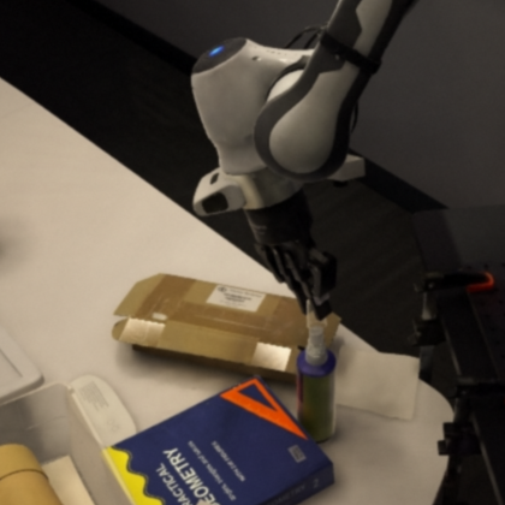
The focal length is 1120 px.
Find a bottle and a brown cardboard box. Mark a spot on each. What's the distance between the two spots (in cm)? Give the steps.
Bottle: at (321, 429), depth ≈ 148.5 cm
Brown cardboard box: at (174, 328), depth ≈ 156.8 cm
Offset across the image ≈ 24.6 cm
Depth offset = 156.8 − 148.5 = 8.3 cm
Straight-line distance = √(offset across the image² + depth offset²) = √(24.6² + 8.3²) = 26.0 cm
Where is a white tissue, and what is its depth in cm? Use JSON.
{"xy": [379, 387], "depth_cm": 158.4}
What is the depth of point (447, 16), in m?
2.62
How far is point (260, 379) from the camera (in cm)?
152.8
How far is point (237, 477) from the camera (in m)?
1.40
